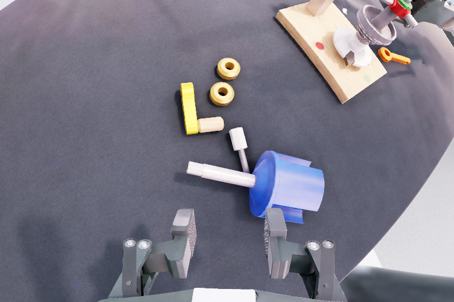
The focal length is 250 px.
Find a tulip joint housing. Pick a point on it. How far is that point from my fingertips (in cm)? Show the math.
Where the fingertips would meet: at (229, 226), depth ≈ 12.6 cm
Tulip joint housing: at (275, 169), depth ≈ 20.4 cm
Ahead = object depth - fingertip depth = 20.4 - 12.6 = 7.8 cm
Right of the fingertips ≈ 3.5 cm
Down from the fingertips ≈ -2.8 cm
Total distance = sqrt(ahead^2 + right^2 + down^2) = sqrt(7.8^2 + 3.5^2 + (-2.8)^2) = 9.0 cm
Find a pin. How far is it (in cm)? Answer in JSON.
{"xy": [238, 144], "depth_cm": 25.0}
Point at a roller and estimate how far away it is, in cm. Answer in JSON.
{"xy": [227, 61], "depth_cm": 26.4}
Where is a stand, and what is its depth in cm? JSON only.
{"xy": [350, 55], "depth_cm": 28.2}
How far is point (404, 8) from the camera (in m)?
0.19
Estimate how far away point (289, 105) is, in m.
0.29
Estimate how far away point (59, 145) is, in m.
0.22
